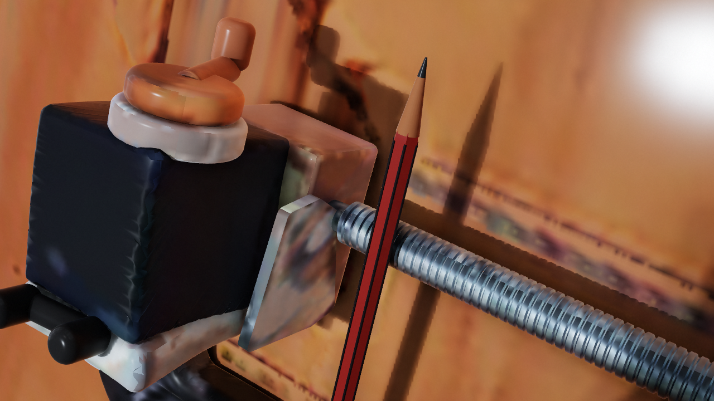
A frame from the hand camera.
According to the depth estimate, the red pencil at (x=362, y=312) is two hundred twenty-eight millimetres from the camera.
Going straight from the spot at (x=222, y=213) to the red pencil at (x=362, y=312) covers forty-seven millimetres.
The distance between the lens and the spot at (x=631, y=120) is two hundred twelve millimetres.
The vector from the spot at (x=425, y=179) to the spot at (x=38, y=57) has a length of one hundred eighty-four millimetres.
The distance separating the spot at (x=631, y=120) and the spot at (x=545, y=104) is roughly twenty-three millimetres.
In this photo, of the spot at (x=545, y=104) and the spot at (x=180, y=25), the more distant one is the spot at (x=180, y=25).
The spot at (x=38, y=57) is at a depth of three hundred forty-one millimetres.
